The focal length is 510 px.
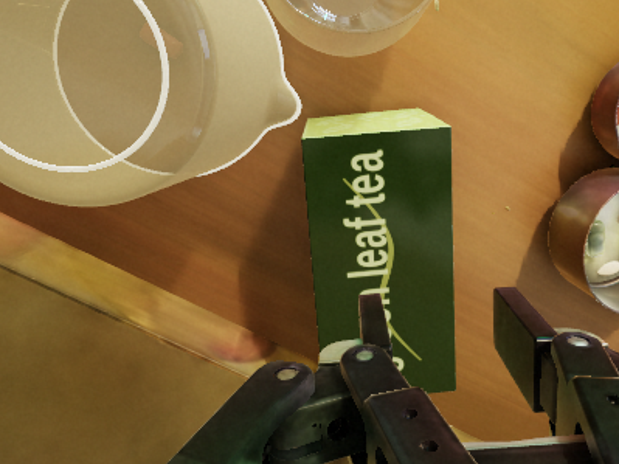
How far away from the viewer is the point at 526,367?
135 mm

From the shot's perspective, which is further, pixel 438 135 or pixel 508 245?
pixel 508 245

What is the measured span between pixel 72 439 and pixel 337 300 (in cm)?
12.4

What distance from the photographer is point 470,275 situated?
328 millimetres

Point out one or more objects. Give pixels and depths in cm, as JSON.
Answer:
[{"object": "clear container", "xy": [101, 24], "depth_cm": 17.2}]

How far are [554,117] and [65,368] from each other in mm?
297

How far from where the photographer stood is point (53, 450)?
8.65 inches

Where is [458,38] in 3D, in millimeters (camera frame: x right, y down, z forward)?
(87, -114, 281)

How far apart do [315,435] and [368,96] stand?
21.9cm

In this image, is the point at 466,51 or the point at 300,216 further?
the point at 300,216

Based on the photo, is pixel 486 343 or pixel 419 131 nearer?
pixel 419 131

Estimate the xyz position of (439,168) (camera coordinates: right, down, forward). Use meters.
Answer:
(0.060, -0.029, 0.224)

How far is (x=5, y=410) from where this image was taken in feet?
0.736

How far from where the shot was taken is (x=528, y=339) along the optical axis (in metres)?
0.132

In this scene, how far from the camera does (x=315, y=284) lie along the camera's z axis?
0.244 m

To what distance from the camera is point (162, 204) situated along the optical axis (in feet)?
1.049

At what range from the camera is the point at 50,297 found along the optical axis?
288mm

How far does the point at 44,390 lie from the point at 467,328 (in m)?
0.244
